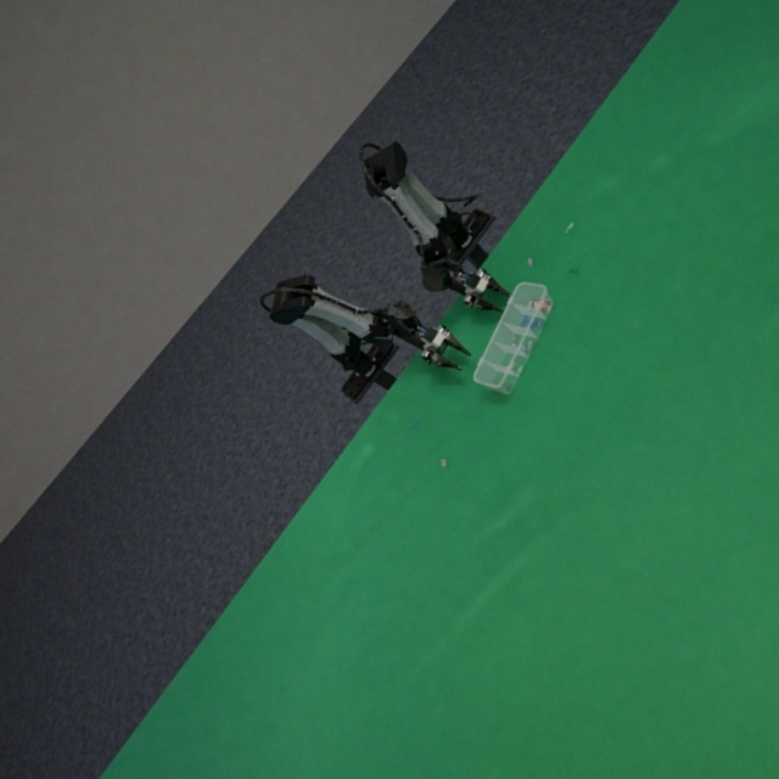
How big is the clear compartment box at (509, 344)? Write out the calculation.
Actual span ≈ 28.5 cm
Endpoints: (489, 388), (538, 283)
Span in pixels = √((538 - 489)² + (388 - 283)²) = 116 px
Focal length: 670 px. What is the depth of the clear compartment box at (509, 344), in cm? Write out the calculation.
Depth = focal length · actual span / span in pixels = 670 · 28.5 / 116 = 164.6 cm
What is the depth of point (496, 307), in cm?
169.9
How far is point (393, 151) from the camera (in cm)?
161.0
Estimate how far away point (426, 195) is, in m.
1.75
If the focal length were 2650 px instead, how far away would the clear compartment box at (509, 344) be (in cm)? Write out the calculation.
Depth = focal length · actual span / span in pixels = 2650 · 28.5 / 116 = 651.1 cm
